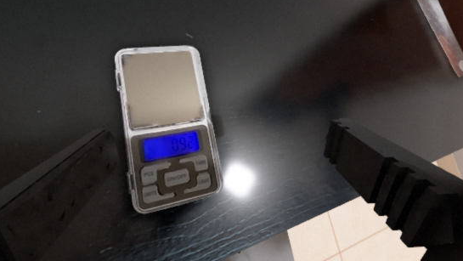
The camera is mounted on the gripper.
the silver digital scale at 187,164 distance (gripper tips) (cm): 6
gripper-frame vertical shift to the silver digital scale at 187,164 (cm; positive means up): -4
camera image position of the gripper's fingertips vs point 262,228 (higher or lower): higher
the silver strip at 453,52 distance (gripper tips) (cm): 38
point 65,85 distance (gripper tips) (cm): 13
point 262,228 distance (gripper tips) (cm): 11
